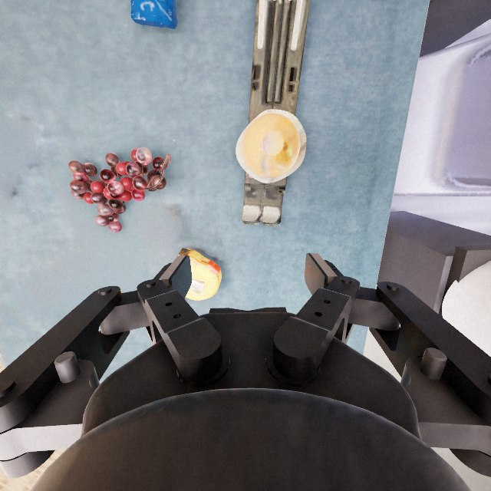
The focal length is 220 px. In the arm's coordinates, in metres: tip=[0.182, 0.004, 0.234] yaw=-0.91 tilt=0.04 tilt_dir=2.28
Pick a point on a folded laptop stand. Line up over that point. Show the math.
Folded laptop stand: pixel (285, 73)
Where the gripper would land: (252, 217)
Offset right in the image ≈ 0.040 m
Offset up in the image ≈ 0.165 m
Image right, in the arm's axes = (cos(yaw), sin(yaw)) = (cos(-0.91), sin(-0.91)) = (0.614, -0.790)
Image up, in the arm's axes = (-sin(yaw), cos(yaw)) = (0.790, 0.614)
Move = offset right × image right + offset up × image up = 0.040 × (0.614, -0.790) + 0.165 × (0.790, 0.614) = (0.155, 0.070) m
New position = tip + move = (0.182, 0.004) + (0.155, 0.070) = (0.337, 0.074) m
Distance to move = √(0.155² + 0.070²) = 0.170 m
Lined up already (within 0.02 m)? 0.170 ≥ 0.02, so no
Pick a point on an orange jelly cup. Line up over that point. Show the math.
Orange jelly cup: pixel (279, 139)
Where the gripper would land: (252, 217)
Offset right in the image ≈ 0.030 m
Offset up in the image ≈ 0.092 m
Image right, in the arm's axes = (cos(yaw), sin(yaw)) = (cos(-0.91), sin(-0.91)) = (0.614, -0.790)
Image up, in the arm's axes = (-sin(yaw), cos(yaw)) = (0.790, 0.614)
Move = offset right × image right + offset up × image up = 0.030 × (0.614, -0.790) + 0.092 × (0.790, 0.614) = (0.091, 0.033) m
New position = tip + move = (0.182, 0.004) + (0.091, 0.033) = (0.273, 0.037) m
Distance to move = √(0.091² + 0.033²) = 0.097 m
Lined up already (within 0.02 m)? 0.097 ≥ 0.02, so no
